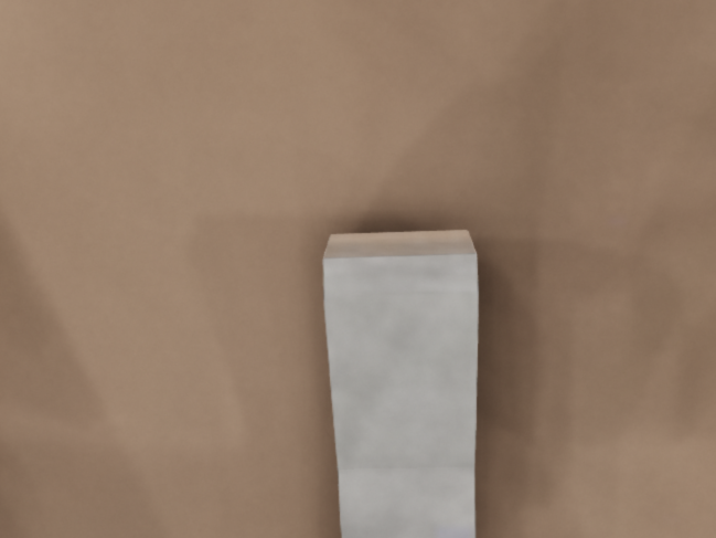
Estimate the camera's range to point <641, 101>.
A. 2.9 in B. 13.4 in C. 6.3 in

C

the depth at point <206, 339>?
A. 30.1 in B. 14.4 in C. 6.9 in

C

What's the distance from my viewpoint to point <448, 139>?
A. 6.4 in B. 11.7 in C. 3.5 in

A

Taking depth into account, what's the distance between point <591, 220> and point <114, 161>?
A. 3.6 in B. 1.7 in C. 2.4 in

A

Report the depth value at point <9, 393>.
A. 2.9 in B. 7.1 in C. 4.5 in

B

